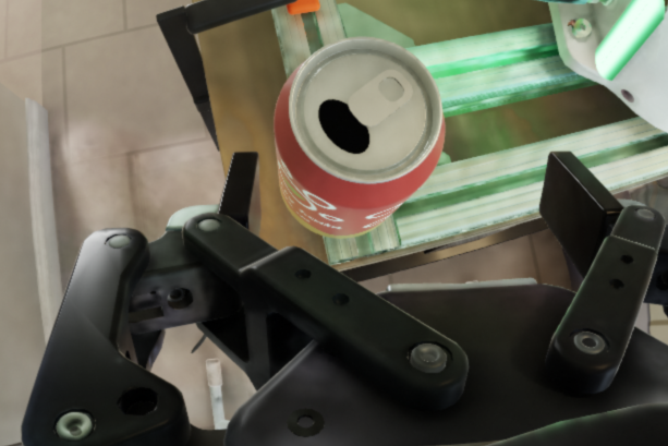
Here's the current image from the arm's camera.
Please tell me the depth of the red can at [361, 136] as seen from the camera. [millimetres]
192 millimetres
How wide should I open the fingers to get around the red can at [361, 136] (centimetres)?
6.0 centimetres
